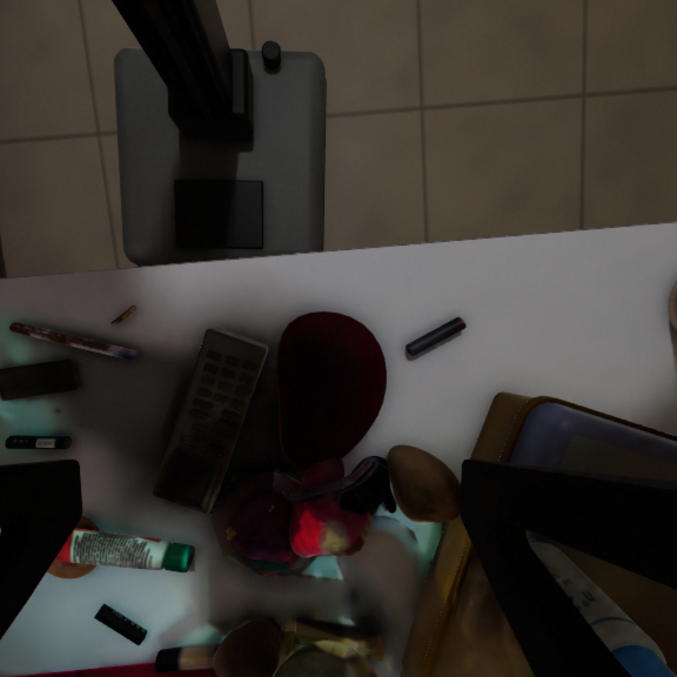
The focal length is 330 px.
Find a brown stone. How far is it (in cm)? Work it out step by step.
Location: (420, 470)
Opposite edges: (391, 487), (457, 479)
Span in the image = √((457 - 391)² + (487 - 479)²) = 66 px
Actual span ≈ 4.7 cm
Distance from the camera = focal length · actual span / span in the image = 330 · 4.7 / 66 = 23.5 cm
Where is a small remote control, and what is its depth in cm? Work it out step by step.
Location: (226, 410)
Opposite edges: (182, 505), (238, 335)
Span in the image = √((238 - 182)² + (505 - 335)²) = 179 px
Actual span ≈ 13.5 cm
Distance from the camera = focal length · actual span / span in the image = 330 · 13.5 / 179 = 24.9 cm
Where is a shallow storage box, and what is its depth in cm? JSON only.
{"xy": [437, 583], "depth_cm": 25.5}
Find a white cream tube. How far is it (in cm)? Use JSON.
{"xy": [91, 551], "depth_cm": 25.4}
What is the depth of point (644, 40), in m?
0.911
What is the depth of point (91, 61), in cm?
90.6
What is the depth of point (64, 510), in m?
0.073
